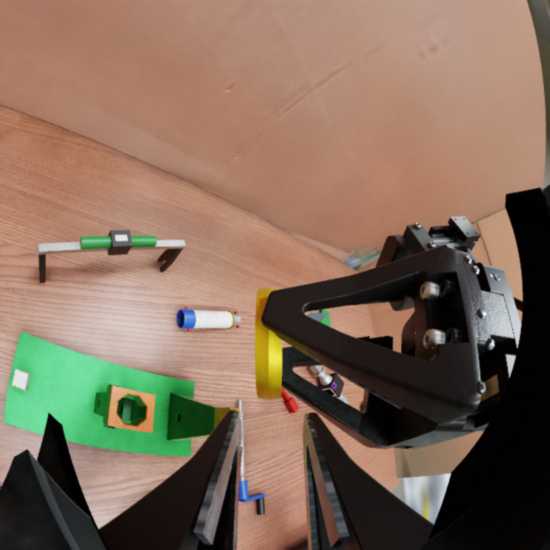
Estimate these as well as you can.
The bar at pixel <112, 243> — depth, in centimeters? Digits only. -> 27.4
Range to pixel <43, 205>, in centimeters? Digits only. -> 29.4
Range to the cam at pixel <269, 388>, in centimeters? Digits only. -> 9.9
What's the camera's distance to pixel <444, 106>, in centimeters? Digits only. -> 38.0
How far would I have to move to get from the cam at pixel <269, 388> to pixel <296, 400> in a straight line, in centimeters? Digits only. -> 47.5
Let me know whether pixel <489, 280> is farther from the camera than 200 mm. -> no
